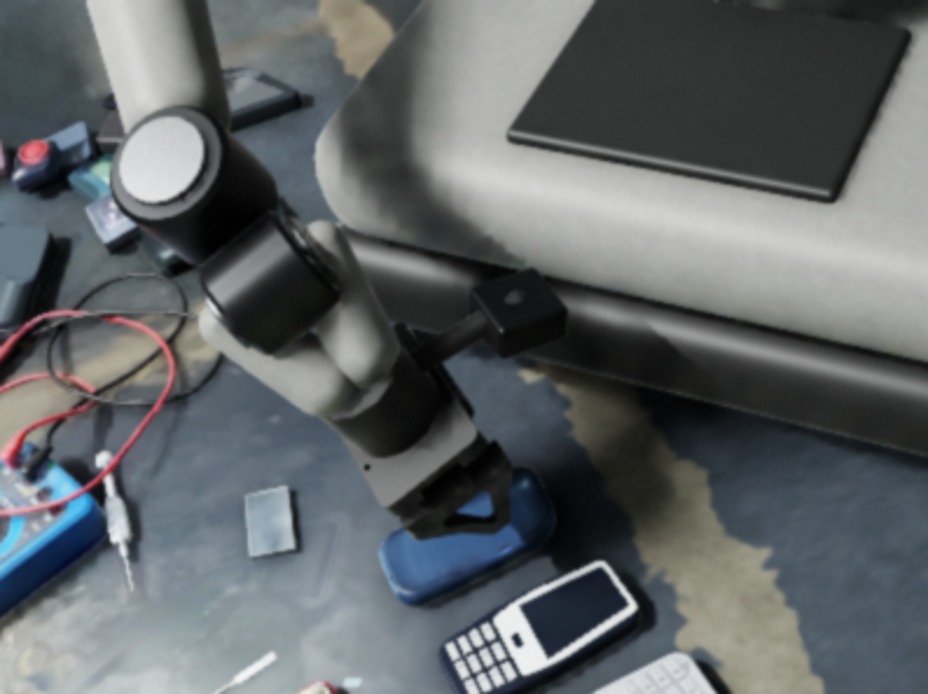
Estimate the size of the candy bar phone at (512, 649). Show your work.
Actual span ~ 12.0 cm
Edges: (448, 682), (631, 590)
Span in pixels = sqrt((631 - 448)**2 + (682 - 590)**2) = 205 px
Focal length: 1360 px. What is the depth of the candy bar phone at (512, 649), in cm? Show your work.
Depth = focal length * actual span / span in pixels = 1360 * 12.0 / 205 = 79.6 cm
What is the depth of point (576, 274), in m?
0.804
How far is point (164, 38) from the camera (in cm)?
67.4
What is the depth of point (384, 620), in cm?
83.7
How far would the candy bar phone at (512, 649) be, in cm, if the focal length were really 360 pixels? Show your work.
Depth = focal length * actual span / span in pixels = 360 * 12.0 / 205 = 21.1 cm
